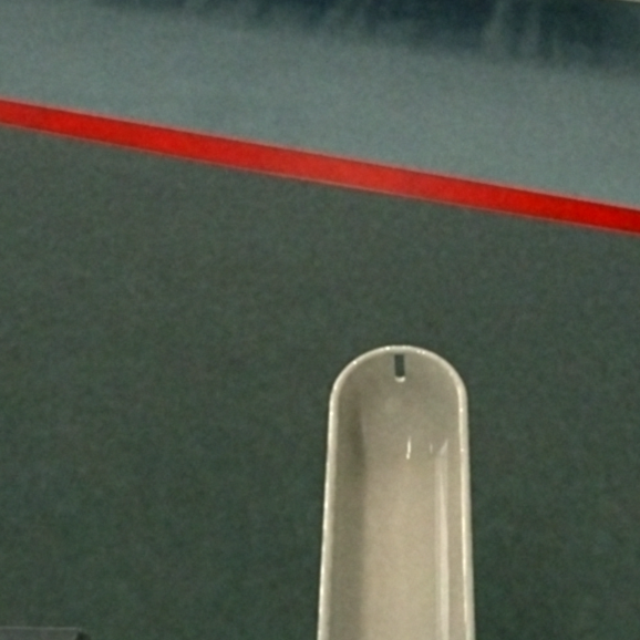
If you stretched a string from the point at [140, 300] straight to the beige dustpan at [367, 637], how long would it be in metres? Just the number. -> 0.26
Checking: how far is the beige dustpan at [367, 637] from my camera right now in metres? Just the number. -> 0.18
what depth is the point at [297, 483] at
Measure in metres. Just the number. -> 0.33
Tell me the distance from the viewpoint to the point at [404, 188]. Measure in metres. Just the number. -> 0.50
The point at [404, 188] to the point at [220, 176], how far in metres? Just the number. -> 0.10
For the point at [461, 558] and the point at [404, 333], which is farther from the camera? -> point at [404, 333]
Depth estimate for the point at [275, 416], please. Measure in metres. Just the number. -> 0.36
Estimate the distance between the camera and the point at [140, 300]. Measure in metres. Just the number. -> 0.42
